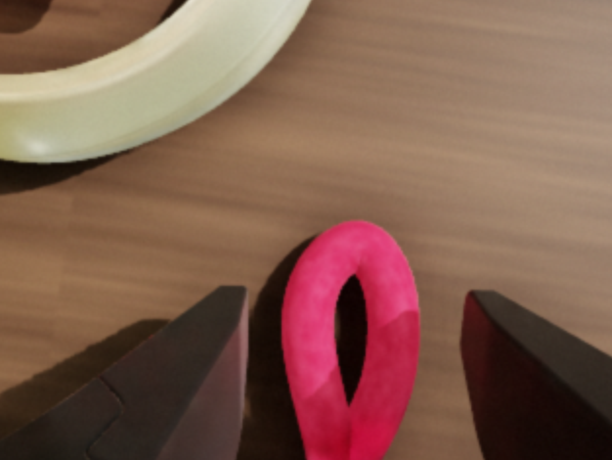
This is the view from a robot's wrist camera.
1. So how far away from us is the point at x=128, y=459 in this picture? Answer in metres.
The point at x=128, y=459 lies at roughly 0.061 m from the camera.
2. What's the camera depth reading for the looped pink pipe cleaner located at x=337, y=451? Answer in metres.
In this image, the depth of the looped pink pipe cleaner located at x=337, y=451 is roughly 0.115 m.
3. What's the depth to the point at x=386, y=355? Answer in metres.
Looking through the camera, the point at x=386, y=355 is about 0.117 m away.
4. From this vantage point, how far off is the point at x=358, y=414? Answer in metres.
As far as I can tell, the point at x=358, y=414 is 0.118 m from the camera.
